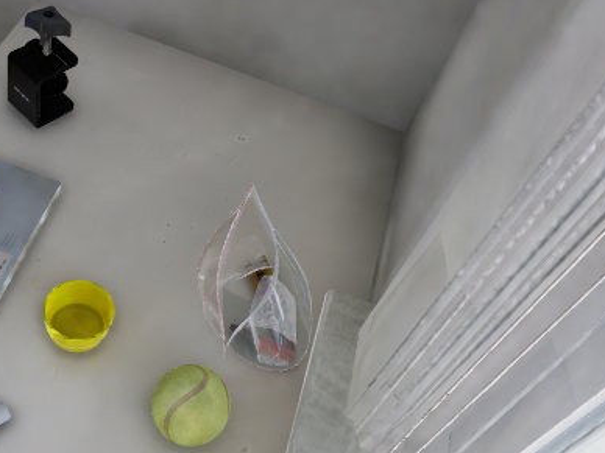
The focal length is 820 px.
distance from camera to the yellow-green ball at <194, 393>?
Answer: About 625 mm.
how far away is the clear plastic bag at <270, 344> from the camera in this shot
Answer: About 713 mm.
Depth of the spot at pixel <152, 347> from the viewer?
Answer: About 706 mm.
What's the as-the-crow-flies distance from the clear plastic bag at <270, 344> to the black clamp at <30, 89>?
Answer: About 338 mm.
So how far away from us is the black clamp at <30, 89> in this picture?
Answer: About 771 mm.
